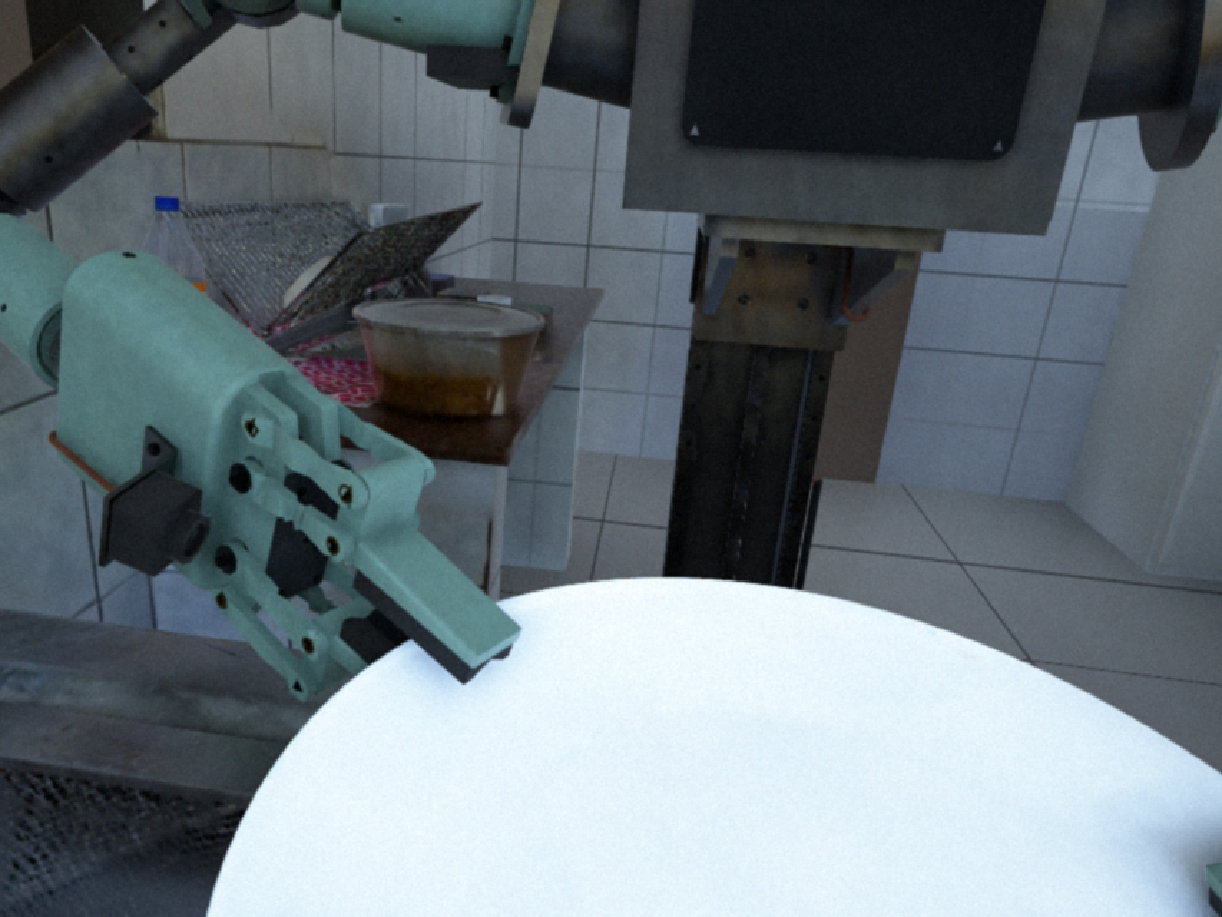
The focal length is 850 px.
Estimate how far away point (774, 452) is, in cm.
89.9
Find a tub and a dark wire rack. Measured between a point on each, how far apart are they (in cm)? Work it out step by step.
Tub: at (424, 380), depth ≈ 115.3 cm
Dark wire rack: at (409, 255), depth ≈ 162.5 cm
Difference across the image ≈ 29.6 cm
Depth difference = 162.5 − 115.3 = 47.2 cm
Distance = √(difference across the image² + depth difference²) = √(29.6² + 47.2²) = 55.7 cm
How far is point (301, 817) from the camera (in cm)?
20.6
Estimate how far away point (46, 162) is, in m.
0.604
